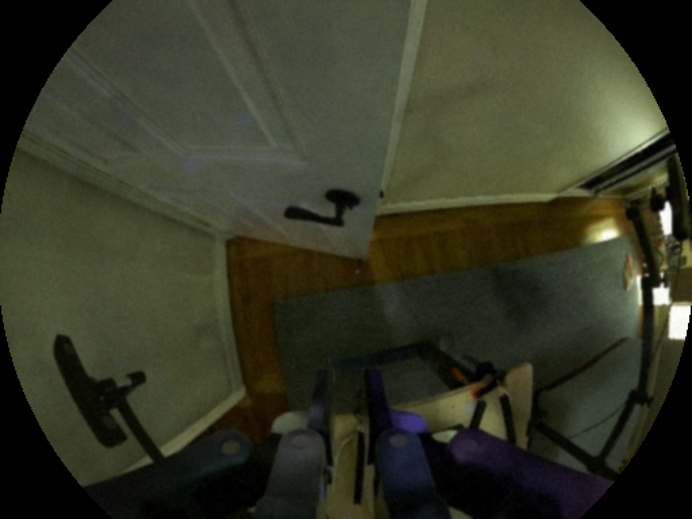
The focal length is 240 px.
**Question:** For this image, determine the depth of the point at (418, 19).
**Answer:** ~23.6 centimeters

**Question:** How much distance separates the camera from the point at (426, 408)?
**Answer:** ~45.9 centimeters

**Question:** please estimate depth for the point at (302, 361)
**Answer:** ~126.2 centimeters

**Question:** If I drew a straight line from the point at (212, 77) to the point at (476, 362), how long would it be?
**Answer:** ~80.8 centimeters

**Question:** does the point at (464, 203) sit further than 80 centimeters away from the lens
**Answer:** Yes

